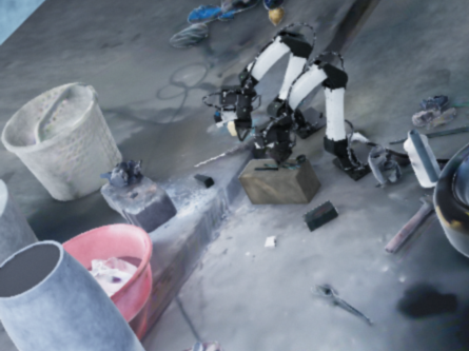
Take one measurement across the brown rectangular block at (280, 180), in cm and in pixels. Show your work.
True size ≈ 29.8 cm
Edge pixels: (240, 182), (319, 180)
Size in pixels = √((319 - 240)² + (182 - 180)²) = 79 px
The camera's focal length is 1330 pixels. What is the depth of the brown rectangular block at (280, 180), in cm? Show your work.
Distance from the camera = focal length × true size / size in pixels = 1330 × 29.8 / 79 = 501.7 cm
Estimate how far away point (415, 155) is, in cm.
456.1
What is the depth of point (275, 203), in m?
4.950
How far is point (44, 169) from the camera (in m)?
5.474
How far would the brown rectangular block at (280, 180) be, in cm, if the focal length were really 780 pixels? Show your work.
Distance from the camera = focal length × true size / size in pixels = 780 × 29.8 / 79 = 294.2 cm
